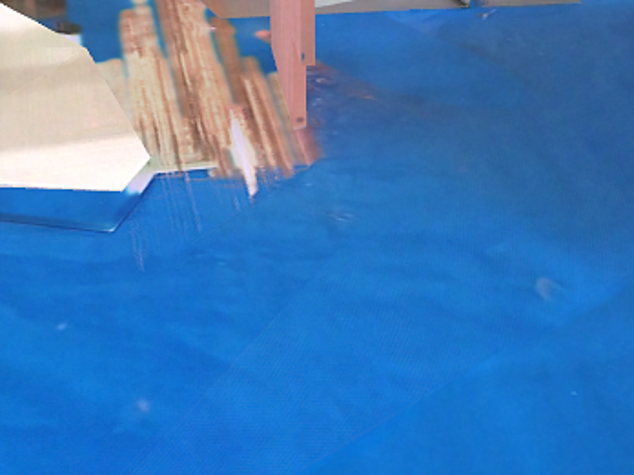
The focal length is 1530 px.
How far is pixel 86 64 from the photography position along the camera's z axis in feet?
6.989

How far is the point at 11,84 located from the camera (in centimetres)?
209.5

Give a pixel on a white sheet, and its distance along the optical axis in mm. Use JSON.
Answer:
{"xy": [62, 130], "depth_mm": 1982}

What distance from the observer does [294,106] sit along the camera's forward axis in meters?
2.062

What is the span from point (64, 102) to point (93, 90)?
47 mm

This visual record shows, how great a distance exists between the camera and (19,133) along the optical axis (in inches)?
77.99

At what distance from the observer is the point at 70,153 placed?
1931 millimetres

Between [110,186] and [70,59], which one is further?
[70,59]

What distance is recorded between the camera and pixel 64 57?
2.153 m

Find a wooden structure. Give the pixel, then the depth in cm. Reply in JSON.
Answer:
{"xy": [290, 68], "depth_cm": 205.9}

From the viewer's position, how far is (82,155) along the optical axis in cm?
192.5

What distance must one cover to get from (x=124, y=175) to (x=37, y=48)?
397 millimetres

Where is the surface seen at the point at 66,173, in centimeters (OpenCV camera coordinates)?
(-30.4, -7.8, 189.0)

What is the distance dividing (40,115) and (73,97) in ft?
0.190

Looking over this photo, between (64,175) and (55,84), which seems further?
(55,84)

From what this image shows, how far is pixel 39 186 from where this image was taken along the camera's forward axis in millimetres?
1867

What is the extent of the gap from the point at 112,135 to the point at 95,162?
67mm

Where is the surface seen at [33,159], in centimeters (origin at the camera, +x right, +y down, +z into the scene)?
(-35.0, -9.7, 192.5)
